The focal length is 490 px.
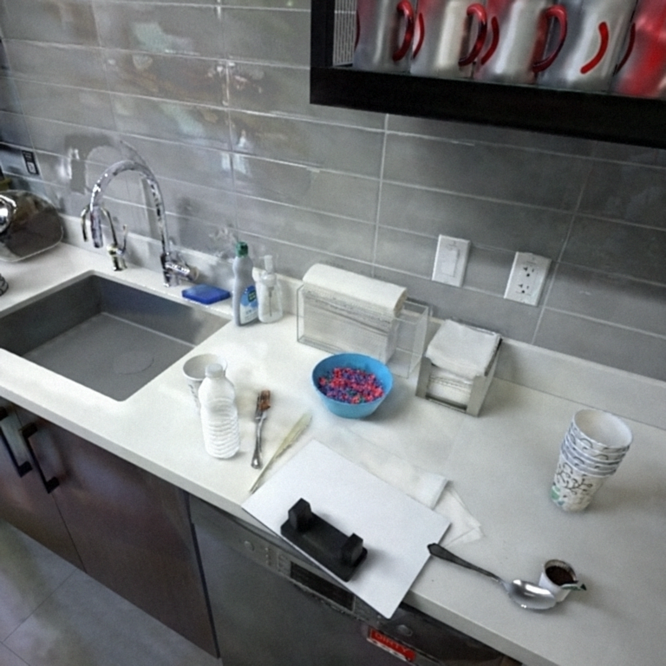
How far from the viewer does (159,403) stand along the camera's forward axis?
1047 mm

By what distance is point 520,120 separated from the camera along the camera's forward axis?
1.982 ft

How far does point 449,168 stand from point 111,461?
0.934 meters

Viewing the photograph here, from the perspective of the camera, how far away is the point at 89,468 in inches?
43.18

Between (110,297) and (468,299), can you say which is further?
(110,297)

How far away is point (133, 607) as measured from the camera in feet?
5.006

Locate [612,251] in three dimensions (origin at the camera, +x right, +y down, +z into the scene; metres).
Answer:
(0.538, -0.158, 0.934)

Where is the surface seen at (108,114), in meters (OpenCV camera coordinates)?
(-0.623, -0.609, 1.350)

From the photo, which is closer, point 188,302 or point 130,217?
point 188,302

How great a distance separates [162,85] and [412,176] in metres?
0.688

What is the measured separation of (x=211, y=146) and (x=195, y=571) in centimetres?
102.9

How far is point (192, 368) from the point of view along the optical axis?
1.006 meters

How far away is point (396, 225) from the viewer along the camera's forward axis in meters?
1.115

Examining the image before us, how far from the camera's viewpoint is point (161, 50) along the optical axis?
3.855ft

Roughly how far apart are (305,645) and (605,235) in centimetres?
101.3

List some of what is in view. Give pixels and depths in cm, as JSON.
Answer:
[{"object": "white board", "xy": [400, 532], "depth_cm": 80.1}, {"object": "clear soap dispenser", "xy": [268, 306], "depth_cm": 129.8}, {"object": "folded paper towels", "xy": [335, 275], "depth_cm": 115.8}, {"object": "paper towel", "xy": [400, 473], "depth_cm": 91.1}, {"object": "black holder", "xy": [351, 550], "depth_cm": 71.9}]

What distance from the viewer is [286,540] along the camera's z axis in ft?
2.569

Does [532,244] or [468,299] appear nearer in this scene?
[532,244]
